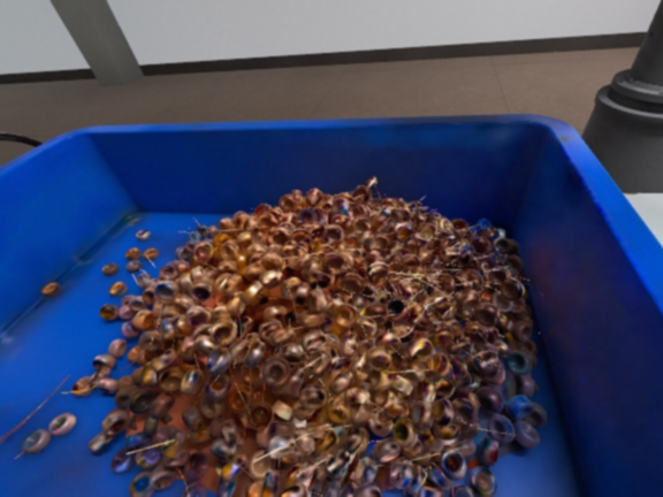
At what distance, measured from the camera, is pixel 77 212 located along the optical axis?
323 millimetres

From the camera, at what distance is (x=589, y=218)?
0.150 meters

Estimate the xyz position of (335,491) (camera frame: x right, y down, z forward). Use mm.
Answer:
(3, 104, 137)

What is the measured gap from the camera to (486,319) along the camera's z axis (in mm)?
161

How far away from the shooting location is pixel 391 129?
0.243 meters

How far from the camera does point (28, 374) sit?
0.241 meters

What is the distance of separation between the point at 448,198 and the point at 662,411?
20.0 centimetres

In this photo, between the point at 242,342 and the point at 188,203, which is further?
the point at 188,203

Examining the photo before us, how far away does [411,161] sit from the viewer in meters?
0.257

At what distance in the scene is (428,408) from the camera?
144mm

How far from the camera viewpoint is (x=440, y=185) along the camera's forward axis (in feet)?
0.873

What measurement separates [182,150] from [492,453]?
0.323 meters

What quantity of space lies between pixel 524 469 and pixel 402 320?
9.4 cm

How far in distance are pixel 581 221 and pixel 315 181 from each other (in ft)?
0.667

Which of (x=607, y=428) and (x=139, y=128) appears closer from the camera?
(x=607, y=428)

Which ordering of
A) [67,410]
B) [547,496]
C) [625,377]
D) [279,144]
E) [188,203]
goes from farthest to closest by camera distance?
1. [188,203]
2. [279,144]
3. [67,410]
4. [547,496]
5. [625,377]

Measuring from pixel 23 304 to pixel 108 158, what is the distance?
14.6cm

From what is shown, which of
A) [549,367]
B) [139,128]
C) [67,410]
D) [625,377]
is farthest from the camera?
[139,128]

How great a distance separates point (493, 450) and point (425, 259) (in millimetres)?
99

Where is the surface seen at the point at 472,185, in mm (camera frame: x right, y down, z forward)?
(119, -53, 259)

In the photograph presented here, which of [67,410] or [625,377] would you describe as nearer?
[625,377]

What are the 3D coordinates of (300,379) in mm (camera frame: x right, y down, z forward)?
(-13, 59, 146)

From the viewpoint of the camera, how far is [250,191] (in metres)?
0.319
